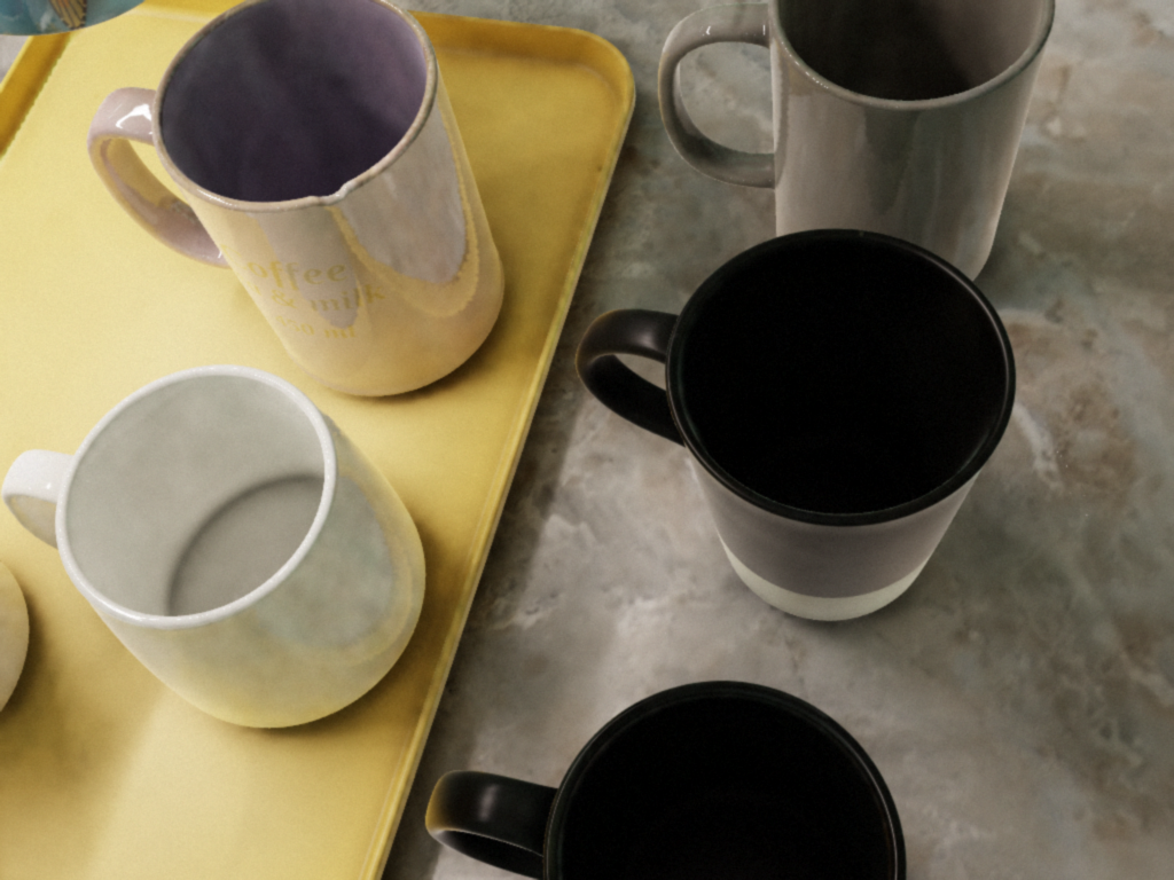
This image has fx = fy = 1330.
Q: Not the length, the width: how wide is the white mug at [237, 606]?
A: Approximately 11.4 cm
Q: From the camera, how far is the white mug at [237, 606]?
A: Approximately 34.9 cm
